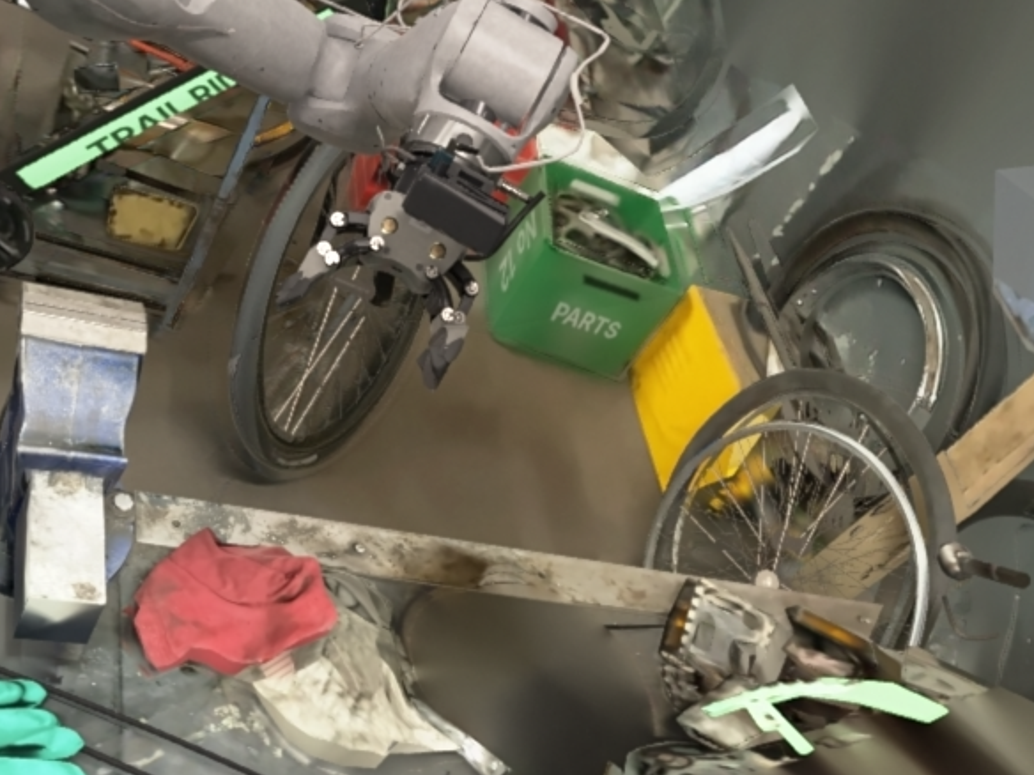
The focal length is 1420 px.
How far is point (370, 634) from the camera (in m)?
1.107
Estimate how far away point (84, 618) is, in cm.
99.4
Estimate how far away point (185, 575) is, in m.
1.113
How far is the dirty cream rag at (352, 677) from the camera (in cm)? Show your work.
Physical size ≈ 10.9 cm
Edge pixels: (271, 715), (398, 656)
Size in pixels = √((398 − 271)² + (715 − 656)²) = 140 px
Depth = focal length × physical size / size in pixels = 1420 × 10.9 / 140 = 110.6 cm
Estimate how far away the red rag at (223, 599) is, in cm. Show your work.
Physical size ≈ 14.6 cm
Edge pixels: (138, 632), (318, 564)
Size in pixels = √((318 − 138)² + (632 − 564)²) = 192 px
Depth = focal length × physical size / size in pixels = 1420 × 14.6 / 192 = 108.0 cm
